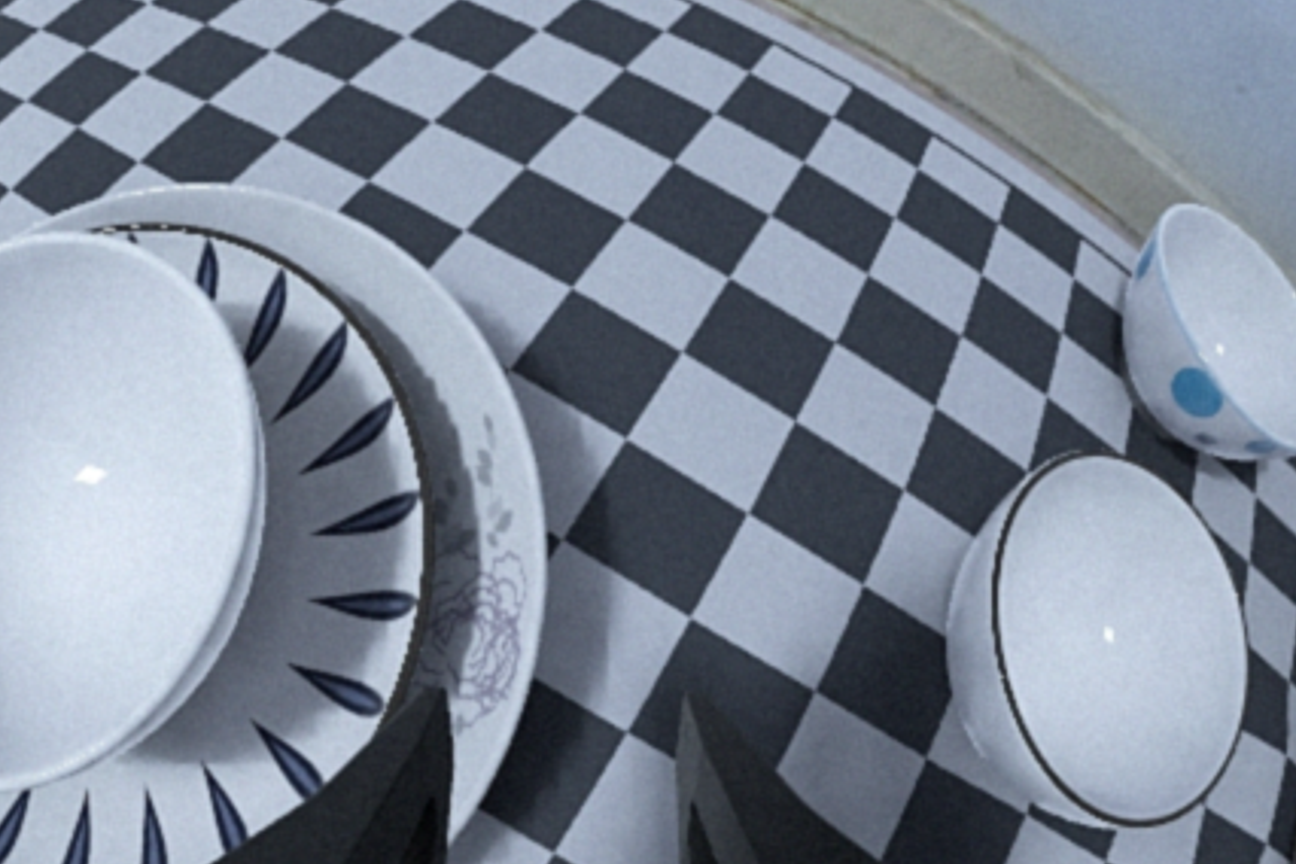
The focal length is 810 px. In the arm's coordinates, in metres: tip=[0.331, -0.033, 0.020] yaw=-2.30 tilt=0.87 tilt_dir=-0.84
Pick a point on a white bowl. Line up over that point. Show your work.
White bowl: pixel (1063, 640)
Spot straight below the gripper: (514, 760)
Offset right in the picture ≈ 0.183 m
Offset up in the picture ≈ 0.036 m
Picture right, in the arm's axes = (cos(yaw), sin(yaw)) = (cos(-2.30), sin(-2.30)) = (-0.666, -0.746)
Picture up, in the arm's axes = (-sin(yaw), cos(yaw)) = (0.746, -0.666)
Move = offset right · picture right + offset up · picture up = 0.183 · (-0.666, -0.746) + 0.036 · (0.746, -0.666) = (-0.095, -0.160) m
New position = tip + move = (0.331, -0.033) + (-0.095, -0.160) = (0.236, -0.193) m
Distance to move = √((-0.095)² + (-0.160)²) = 0.186 m
Lined up to begin with (within 0.02 m)? 0.186 ≥ 0.02, so no
